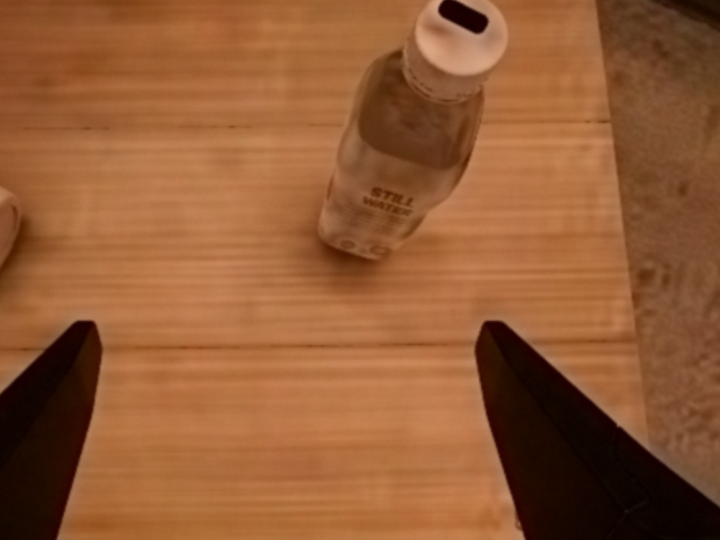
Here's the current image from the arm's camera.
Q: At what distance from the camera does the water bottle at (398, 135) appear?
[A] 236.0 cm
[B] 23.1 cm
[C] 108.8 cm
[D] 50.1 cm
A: B
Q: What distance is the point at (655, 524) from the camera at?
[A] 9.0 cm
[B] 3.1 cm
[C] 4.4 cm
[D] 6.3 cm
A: A
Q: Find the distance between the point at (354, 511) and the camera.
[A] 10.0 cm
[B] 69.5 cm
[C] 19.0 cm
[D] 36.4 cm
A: D
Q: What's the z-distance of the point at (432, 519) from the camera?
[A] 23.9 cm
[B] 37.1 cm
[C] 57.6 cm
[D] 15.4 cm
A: B
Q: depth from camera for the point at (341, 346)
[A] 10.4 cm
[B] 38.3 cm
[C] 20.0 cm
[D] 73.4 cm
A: B
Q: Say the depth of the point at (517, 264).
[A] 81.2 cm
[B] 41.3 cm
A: B
